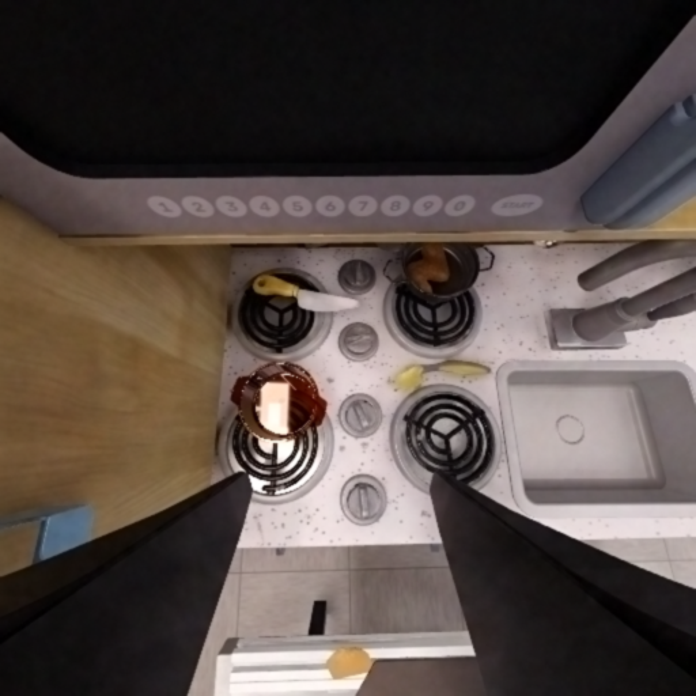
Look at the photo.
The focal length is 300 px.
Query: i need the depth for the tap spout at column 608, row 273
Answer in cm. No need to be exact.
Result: 27
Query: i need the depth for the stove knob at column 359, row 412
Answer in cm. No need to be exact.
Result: 36
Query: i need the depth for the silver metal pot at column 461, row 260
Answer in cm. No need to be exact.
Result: 41
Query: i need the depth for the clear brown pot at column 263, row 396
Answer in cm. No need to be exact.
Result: 36
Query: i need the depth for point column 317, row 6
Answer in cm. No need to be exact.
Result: 8
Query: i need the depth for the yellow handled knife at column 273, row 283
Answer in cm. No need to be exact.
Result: 39
